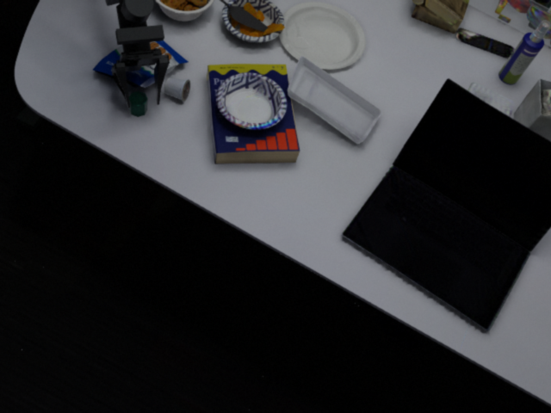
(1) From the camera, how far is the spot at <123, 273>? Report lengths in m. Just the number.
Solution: 2.08
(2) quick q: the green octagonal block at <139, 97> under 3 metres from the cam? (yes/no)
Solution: Yes
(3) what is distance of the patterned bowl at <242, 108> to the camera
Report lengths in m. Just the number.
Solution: 1.48
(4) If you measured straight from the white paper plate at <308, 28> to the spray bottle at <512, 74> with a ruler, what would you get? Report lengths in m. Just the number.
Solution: 0.52
